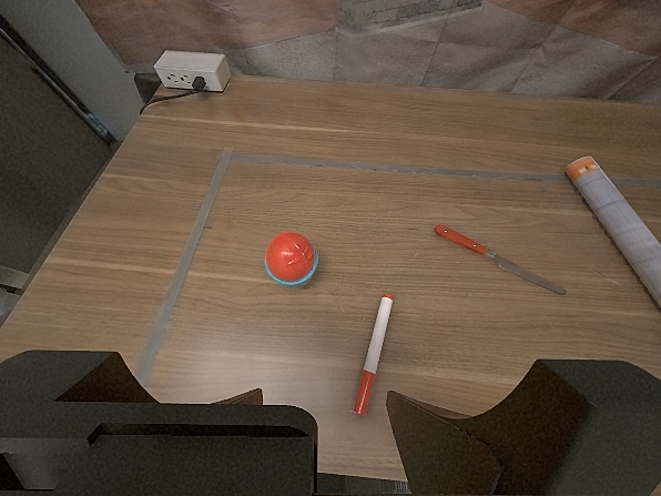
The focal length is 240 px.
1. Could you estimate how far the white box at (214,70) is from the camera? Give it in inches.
~20.2 inches.
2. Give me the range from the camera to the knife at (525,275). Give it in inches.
~14.6 inches.
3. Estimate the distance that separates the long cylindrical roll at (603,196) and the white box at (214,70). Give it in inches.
~30.8 inches.
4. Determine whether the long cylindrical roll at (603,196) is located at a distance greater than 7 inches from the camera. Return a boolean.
True
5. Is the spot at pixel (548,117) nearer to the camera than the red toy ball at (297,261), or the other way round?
The red toy ball at (297,261).
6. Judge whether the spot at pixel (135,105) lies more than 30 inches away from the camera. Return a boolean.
True
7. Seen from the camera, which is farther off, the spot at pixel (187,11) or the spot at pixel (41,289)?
The spot at pixel (187,11).
